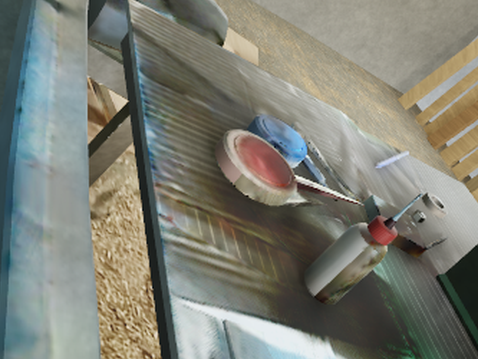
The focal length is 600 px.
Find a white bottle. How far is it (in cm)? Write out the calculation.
Pixel: (358, 249)
Edge pixels: (328, 248), (360, 280)
Apparent span = sqrt((360 - 328)^2 + (280 - 248)^2) = 45 px
Real span ≈ 3.8 cm
Distance = focal length * real span / apparent span = 600 * 3.8 / 45 = 50.7 cm
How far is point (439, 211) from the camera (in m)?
0.895
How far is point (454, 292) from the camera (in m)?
0.709
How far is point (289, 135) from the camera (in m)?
0.700
